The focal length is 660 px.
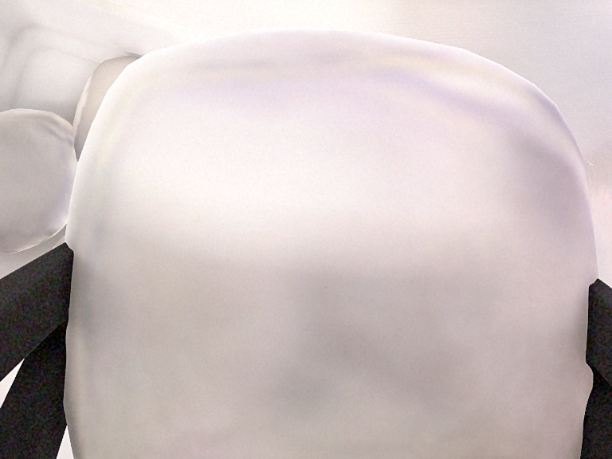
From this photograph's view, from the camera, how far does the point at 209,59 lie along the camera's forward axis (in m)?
0.105

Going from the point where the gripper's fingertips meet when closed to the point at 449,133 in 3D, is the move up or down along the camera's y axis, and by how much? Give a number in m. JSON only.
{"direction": "up", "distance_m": 0.023}

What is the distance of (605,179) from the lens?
1.321ft

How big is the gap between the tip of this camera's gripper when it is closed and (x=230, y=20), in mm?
293

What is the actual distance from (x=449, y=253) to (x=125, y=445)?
5.5cm

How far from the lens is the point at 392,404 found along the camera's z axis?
9.4 cm

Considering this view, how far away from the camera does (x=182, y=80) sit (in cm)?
10.4

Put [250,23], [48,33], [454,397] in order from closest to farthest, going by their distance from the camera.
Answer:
[454,397] → [250,23] → [48,33]

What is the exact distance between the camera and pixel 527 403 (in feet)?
0.314

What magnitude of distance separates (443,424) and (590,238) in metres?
0.037

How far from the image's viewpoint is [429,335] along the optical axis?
0.095 metres

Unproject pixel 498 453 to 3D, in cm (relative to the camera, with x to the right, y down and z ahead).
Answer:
(2.7, 3.2, 9.5)

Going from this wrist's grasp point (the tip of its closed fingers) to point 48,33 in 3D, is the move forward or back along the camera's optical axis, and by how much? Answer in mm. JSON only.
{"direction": "forward", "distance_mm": 372}

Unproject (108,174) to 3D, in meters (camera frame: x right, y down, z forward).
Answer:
(-0.031, -0.009, 0.103)

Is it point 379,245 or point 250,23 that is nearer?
point 379,245

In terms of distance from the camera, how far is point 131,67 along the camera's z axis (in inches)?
4.34

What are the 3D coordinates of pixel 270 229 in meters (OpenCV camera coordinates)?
(-0.005, 0.000, 0.097)

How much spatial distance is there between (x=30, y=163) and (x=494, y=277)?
1.328 feet

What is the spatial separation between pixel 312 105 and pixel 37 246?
422mm

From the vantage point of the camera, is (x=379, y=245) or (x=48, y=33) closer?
(x=379, y=245)

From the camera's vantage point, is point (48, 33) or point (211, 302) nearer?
point (211, 302)

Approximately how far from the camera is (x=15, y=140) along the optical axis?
1.449ft

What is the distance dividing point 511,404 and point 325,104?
51mm

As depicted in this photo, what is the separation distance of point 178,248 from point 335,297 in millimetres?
24

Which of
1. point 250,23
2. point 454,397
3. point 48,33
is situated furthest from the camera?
point 48,33

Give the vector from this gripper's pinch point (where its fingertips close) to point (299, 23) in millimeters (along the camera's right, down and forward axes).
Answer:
(-7, -119, 238)

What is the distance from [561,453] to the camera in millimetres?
98
